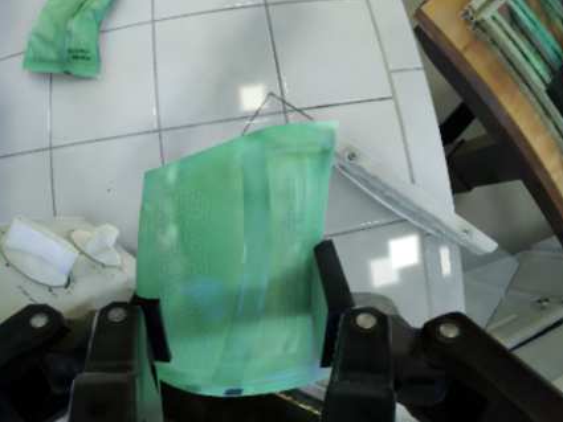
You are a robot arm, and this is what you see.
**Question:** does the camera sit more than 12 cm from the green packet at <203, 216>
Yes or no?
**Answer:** no

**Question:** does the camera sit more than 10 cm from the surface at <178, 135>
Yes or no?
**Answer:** yes

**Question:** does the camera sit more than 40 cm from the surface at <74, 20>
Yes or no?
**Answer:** no

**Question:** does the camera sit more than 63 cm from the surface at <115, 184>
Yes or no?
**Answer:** no

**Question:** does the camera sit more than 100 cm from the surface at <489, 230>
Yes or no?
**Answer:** yes

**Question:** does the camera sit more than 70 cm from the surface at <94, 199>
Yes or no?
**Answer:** no

